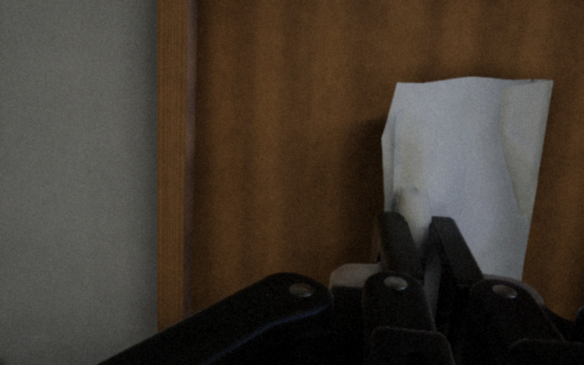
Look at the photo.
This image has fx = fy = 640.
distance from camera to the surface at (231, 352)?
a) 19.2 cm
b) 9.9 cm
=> b
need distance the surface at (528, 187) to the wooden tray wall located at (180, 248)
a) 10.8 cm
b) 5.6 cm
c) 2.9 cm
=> a
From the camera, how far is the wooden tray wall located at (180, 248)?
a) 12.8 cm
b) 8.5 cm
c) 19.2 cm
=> c
